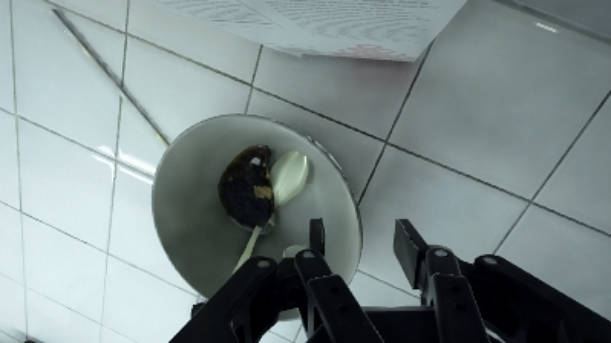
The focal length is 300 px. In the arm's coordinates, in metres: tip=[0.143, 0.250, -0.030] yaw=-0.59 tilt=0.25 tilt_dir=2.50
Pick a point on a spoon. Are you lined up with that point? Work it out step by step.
Spoon: at (293, 172)
Where the gripper would land: (358, 229)
Gap right in the image ≈ -0.059 m
Gap up in the image ≈ 0.016 m
Image right, in the arm's axes = (cos(yaw), sin(yaw)) = (cos(-0.59), sin(-0.59)) = (0.831, -0.556)
Image up, in the arm's axes = (-sin(yaw), cos(yaw)) = (0.556, 0.831)
Move = gap right · image right + gap up · image up = -0.059 · (0.831, -0.556) + 0.016 · (0.556, 0.831) = (-0.040, 0.046) m
Goal = tip + move = (0.143, 0.250) + (-0.040, 0.046) = (0.103, 0.296) m
Length of the move = √((-0.040)² + 0.046²) = 0.061 m
Lined up (within 0.02 m)? 0.061 ≥ 0.02, so no
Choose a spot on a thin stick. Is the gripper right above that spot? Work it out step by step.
Thin stick: at (80, 43)
Where the gripper would land: (358, 229)
Gap right in the image ≈ -0.239 m
Gap up in the image ≈ 0.112 m
Image right, in the arm's axes = (cos(yaw), sin(yaw)) = (cos(-0.59), sin(-0.59)) = (0.831, -0.556)
Image up, in the arm's axes = (-sin(yaw), cos(yaw)) = (0.556, 0.831)
Move = gap right · image right + gap up · image up = -0.239 · (0.831, -0.556) + 0.112 · (0.556, 0.831) = (-0.136, 0.226) m
Goal = tip + move = (0.143, 0.250) + (-0.136, 0.226) = (0.007, 0.476) m
Length of the move = √((-0.136)² + 0.226²) = 0.264 m
Lined up (within 0.02 m)? 0.264 ≥ 0.02, so no
